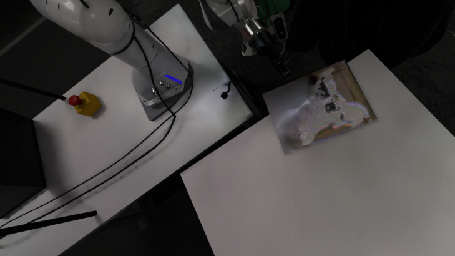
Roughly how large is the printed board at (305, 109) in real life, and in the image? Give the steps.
Actual size ~ 28.7 cm
Edges: (273, 122), (361, 89)
Apparent size = sqrt((361 - 273)**2 + (122 - 89)**2) = 94 px
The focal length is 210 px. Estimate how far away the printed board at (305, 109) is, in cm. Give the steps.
Depth = focal length * actual size / apparent size = 210 * 28.7 / 94 = 64.1 cm
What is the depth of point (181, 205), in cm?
147.7
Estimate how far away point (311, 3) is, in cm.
80.4
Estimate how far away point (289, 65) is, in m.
1.515
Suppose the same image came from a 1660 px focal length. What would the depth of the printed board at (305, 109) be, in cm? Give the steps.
Depth = focal length * actual size / apparent size = 1660 * 28.7 / 94 = 506.8 cm
